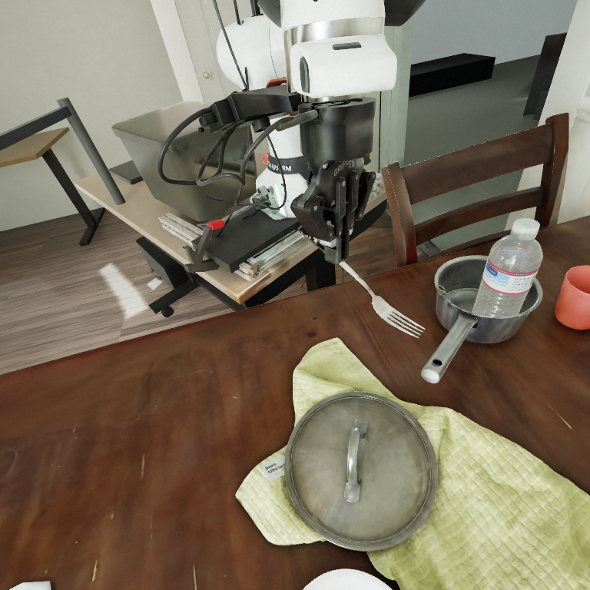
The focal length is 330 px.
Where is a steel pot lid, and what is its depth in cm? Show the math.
Pixel: (369, 439)
Edge pixels: (308, 524), (414, 417)
Size in the image = √((414 − 308)² + (524 − 417)²) = 151 px
True size ≈ 19.0 cm
Depth = focal length × true size / size in the image = 330 × 19.0 / 151 = 41.5 cm
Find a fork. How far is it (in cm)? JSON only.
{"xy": [382, 309], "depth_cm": 40.8}
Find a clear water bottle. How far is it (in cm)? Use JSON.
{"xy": [506, 274], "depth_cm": 46.0}
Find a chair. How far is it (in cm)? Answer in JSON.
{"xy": [507, 150], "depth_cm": 72.2}
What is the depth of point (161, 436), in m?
0.511
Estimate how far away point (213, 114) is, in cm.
30.7
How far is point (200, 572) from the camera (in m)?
0.379
